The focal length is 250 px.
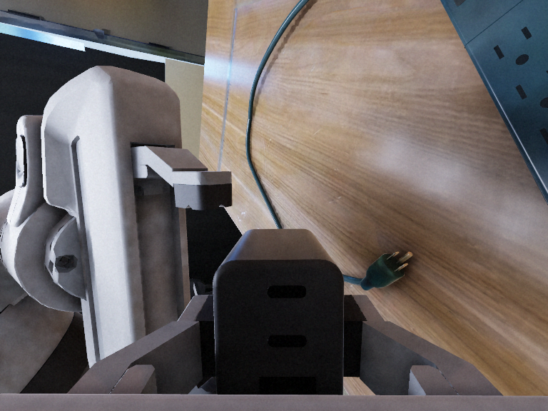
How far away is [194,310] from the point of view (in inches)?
2.94

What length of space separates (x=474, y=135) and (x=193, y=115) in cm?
193.0

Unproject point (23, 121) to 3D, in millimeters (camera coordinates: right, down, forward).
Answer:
(-141, -47, 141)

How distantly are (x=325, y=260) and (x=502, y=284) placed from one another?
204mm

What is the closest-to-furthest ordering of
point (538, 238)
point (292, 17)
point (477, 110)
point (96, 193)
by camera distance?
point (96, 193)
point (538, 238)
point (477, 110)
point (292, 17)

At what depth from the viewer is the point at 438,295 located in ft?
0.723

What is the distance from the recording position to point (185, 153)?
0.119 m

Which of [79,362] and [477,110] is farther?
[79,362]

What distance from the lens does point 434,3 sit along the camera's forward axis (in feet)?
0.678

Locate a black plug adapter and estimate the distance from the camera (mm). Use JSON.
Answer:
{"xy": [285, 348], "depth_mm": 56}

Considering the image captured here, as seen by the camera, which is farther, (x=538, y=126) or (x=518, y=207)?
(x=518, y=207)

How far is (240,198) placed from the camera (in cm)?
58.9

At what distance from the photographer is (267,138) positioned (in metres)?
0.459

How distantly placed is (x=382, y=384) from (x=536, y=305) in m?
0.180

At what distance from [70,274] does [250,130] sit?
0.419 m

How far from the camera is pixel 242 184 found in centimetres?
56.9

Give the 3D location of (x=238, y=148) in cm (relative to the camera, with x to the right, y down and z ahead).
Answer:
(-8.1, -13.2, 57.5)

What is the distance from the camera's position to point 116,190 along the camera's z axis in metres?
0.113
